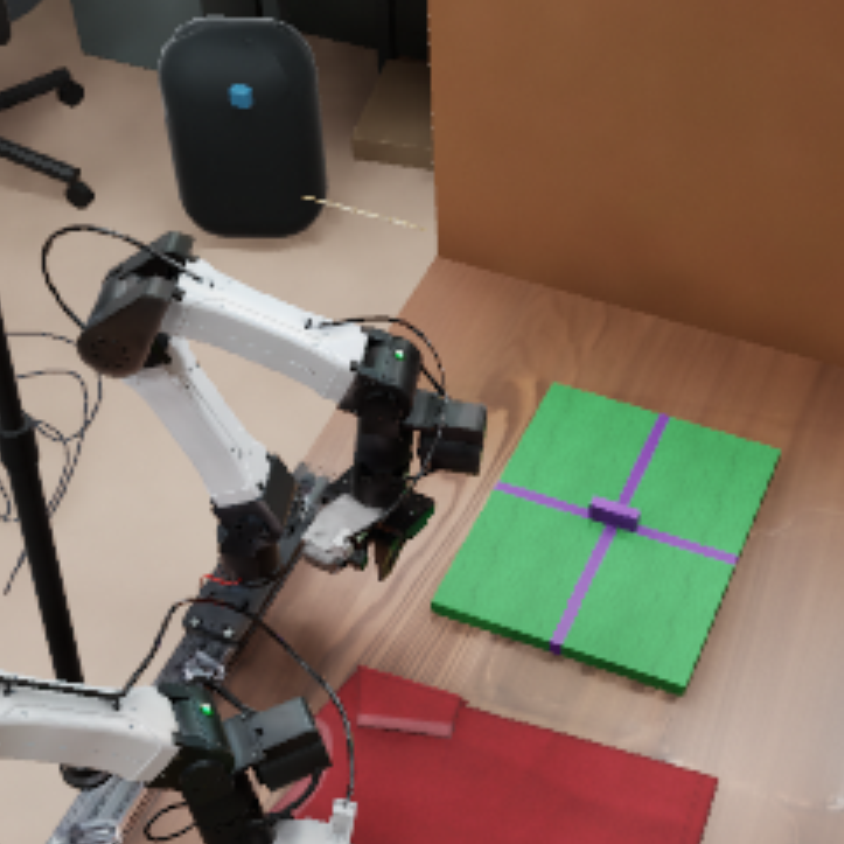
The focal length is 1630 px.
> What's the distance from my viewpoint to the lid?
roughly 5.9 feet
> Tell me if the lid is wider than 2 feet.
no
